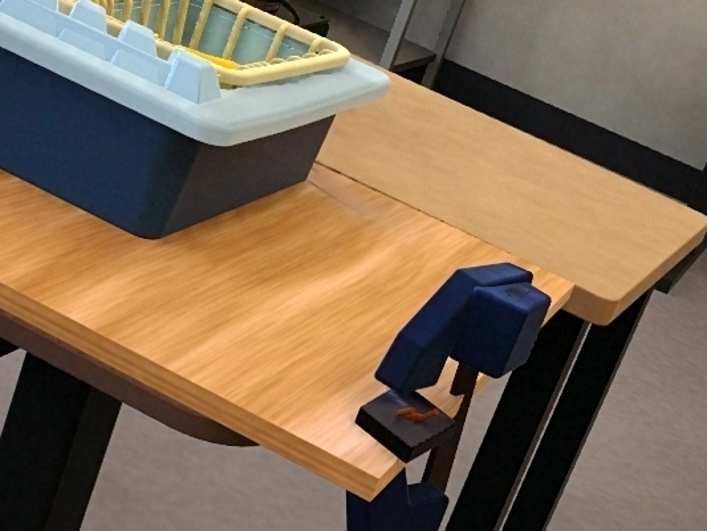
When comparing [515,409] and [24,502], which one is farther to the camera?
[515,409]

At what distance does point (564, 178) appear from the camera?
1.462 m

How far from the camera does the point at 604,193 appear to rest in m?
1.464

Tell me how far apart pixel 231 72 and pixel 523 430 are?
0.475 m

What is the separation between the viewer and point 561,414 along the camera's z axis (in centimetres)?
155.8

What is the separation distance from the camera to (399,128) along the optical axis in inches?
56.09

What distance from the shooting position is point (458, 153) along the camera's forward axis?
141.4 cm

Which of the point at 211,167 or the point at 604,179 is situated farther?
the point at 604,179

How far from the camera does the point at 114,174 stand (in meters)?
0.880

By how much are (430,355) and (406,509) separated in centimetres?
10.1

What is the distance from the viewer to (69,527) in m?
0.980

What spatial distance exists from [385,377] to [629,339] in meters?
0.801

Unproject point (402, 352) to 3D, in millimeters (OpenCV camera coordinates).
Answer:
(23, 41, 772)

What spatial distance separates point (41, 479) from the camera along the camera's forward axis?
36.69 inches

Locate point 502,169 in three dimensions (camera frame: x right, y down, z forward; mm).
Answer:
(129, -83, 1416)

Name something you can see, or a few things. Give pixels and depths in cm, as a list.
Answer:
- yellow dish rack (255,73): 92.3 cm
- blue clamp (482,335): 78.6 cm

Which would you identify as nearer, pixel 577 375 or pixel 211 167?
pixel 211 167

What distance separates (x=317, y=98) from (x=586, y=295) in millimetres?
318
